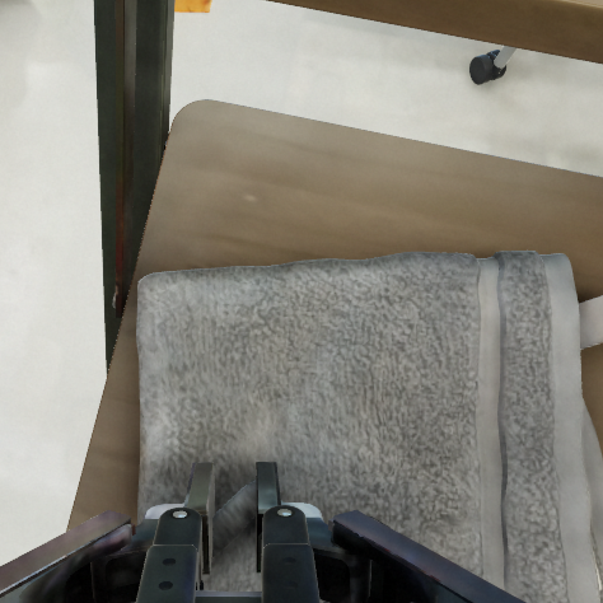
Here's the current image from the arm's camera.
> What is the distance between the camera and the spot at pixel (519,514)? Use meters.
0.217 metres
> Please compare the spot at pixel (253,220) and the spot at pixel (400,383) and say which is nearer to the camera.
The spot at pixel (400,383)
> Guess how far the spot at pixel (4,183) is from the lens. Use meters.
1.011 metres
> How far away from the viewer does the spot at pixel (111,520) sit? Use meters.
0.149 metres
> is the spot at pixel (73,26) further away than 0.7 metres from cam
Reply YES or NO.
YES
> How far is the spot at pixel (253,220) from the spot at pixel (519,514)? Use meters.
0.159 metres
> distance from the spot at pixel (400,383) to the spot at pixel (111,520)? Use meters.
0.117 metres
